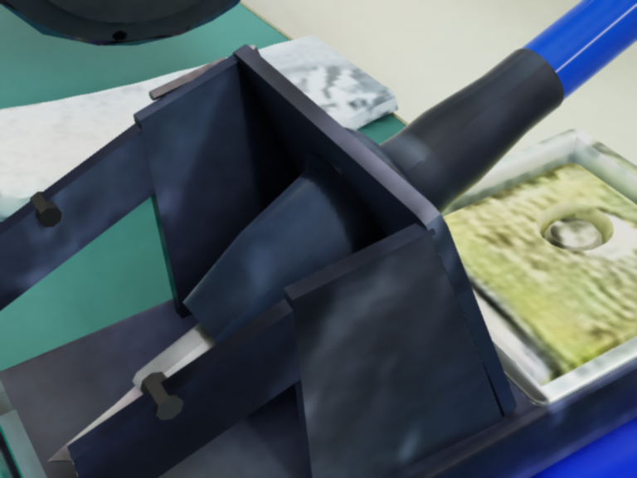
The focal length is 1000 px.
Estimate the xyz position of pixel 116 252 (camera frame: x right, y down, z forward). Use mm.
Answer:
(-83, 6, 412)

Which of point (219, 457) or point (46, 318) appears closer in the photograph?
point (219, 457)

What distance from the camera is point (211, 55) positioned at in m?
0.535

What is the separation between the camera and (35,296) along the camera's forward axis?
0.395 metres

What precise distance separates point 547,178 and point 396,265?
0.114 metres

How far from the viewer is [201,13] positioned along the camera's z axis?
26.7 centimetres

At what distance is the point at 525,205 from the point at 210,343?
0.099 meters

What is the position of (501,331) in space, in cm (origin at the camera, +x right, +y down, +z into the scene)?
(3.9, 2.0, 21.3)

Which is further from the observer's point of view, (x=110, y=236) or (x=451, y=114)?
(x=110, y=236)

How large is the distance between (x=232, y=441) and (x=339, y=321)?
5.1 cm

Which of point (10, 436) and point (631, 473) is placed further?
point (631, 473)

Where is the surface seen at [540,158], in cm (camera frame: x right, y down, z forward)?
(5.7, -2.1, 25.6)

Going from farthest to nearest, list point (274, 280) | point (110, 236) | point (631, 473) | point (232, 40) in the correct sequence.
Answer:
point (232, 40) → point (110, 236) → point (631, 473) → point (274, 280)

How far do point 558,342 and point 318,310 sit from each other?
3.10 inches

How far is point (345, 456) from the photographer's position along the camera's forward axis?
173 mm

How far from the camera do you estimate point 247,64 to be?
18.9 cm

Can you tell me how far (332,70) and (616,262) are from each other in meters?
0.289

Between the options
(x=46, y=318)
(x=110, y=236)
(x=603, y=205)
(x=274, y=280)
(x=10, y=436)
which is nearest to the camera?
(x=10, y=436)

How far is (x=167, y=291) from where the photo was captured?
39.2cm

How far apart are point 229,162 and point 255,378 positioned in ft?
0.211

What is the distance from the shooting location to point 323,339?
0.154 meters

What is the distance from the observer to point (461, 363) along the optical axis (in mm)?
174

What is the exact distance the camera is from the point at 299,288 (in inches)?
5.79
